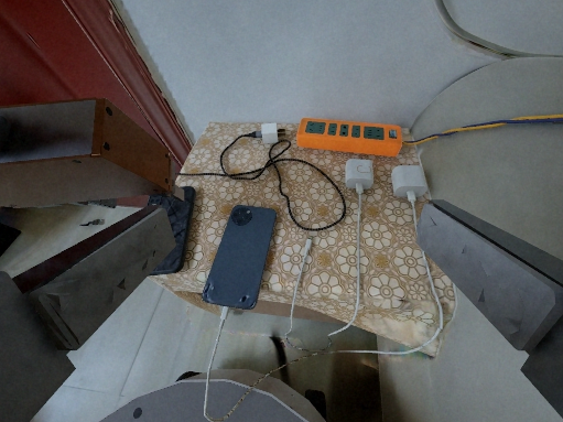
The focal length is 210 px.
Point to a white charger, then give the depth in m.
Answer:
(408,180), 0.311 m

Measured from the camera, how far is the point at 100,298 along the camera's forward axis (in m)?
0.050

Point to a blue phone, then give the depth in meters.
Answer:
[231, 277], 0.284 meters

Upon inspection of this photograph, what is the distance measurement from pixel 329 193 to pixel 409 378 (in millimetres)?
342

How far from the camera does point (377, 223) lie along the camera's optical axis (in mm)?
313

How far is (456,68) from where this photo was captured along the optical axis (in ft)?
1.105

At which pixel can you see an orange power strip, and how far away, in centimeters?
(366,133), 37.7 centimeters

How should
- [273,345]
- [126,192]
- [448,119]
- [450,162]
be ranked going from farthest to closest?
[273,345] > [448,119] > [450,162] > [126,192]

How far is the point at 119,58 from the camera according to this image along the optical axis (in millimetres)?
406

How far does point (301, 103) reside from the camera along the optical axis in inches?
17.06

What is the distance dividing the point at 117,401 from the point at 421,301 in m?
0.841

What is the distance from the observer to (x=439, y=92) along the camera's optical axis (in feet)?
1.216

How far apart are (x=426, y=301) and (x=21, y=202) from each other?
1.439 ft

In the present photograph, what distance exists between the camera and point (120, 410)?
0.336 meters

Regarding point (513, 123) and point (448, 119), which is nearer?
point (513, 123)

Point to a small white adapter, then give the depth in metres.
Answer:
(268, 137), 0.408 metres

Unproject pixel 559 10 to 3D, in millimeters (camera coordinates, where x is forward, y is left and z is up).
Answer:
(262, -373, 268)

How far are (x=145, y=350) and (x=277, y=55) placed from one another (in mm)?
866

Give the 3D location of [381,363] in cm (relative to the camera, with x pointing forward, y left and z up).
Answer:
(47.5, -23.5, -34.9)

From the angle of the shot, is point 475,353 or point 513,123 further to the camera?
point 513,123

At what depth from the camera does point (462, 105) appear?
302 millimetres
